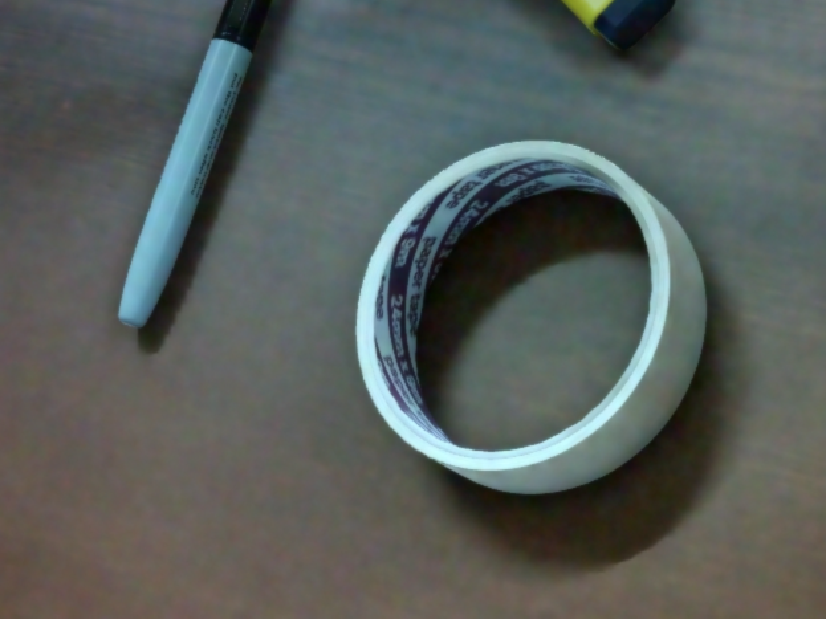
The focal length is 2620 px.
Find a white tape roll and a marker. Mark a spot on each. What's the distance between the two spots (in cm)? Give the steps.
White tape roll: pixel (655, 399), depth ≈ 66.1 cm
Marker: pixel (187, 191), depth ≈ 75.2 cm
Offset in the image plane ≈ 14.0 cm
Depth offset = 75.2 − 66.1 = 9.1 cm
Distance = √(offset in the image plane² + depth offset²) = √(14.0² + 9.1²) = 16.7 cm
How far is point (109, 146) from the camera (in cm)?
78.3
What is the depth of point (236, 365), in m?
0.737
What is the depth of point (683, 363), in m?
0.666
